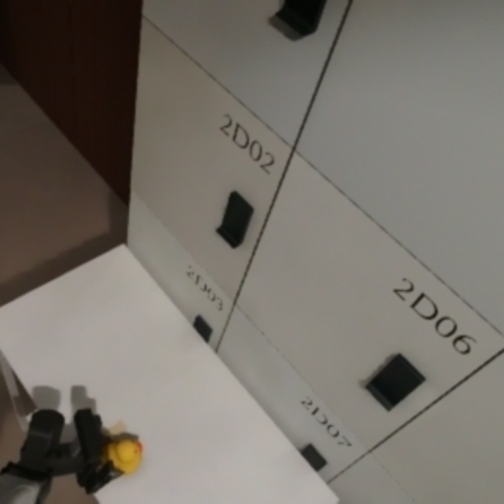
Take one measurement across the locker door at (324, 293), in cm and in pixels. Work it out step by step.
Actual size ~ 37.6 cm
Edge pixels: (261, 237), (440, 396)
Size in pixels = sqrt((440 - 261)**2 + (396 - 237)**2) = 239 px
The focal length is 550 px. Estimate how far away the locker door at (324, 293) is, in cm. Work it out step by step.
Depth = focal length * actual size / size in pixels = 550 * 37.6 / 239 = 86.5 cm
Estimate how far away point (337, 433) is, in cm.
106.0
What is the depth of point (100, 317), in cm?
131.1
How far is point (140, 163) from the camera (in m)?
1.186
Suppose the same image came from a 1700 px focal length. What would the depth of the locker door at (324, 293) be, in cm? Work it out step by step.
Depth = focal length * actual size / size in pixels = 1700 * 37.6 / 239 = 267.4 cm
